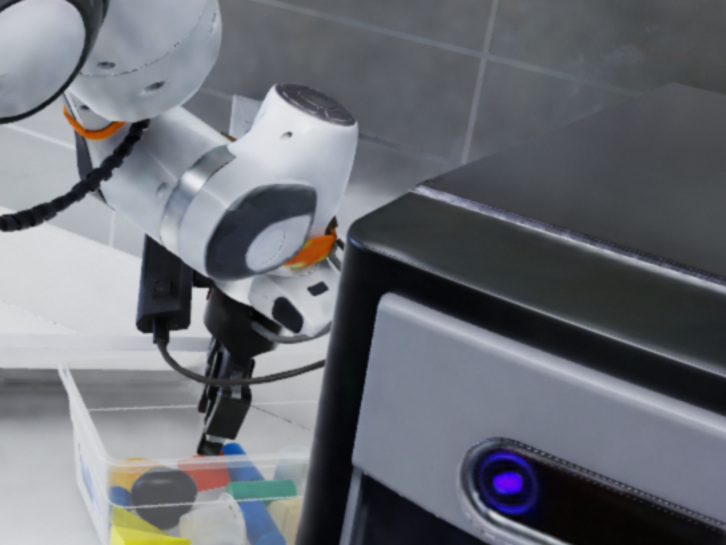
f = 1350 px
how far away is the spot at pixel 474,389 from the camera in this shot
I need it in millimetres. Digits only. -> 607
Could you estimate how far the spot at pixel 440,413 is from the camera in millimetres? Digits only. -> 620
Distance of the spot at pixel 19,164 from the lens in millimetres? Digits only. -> 1553
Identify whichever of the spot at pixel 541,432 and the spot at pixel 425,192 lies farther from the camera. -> spot at pixel 425,192
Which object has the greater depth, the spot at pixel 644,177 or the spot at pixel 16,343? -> spot at pixel 16,343
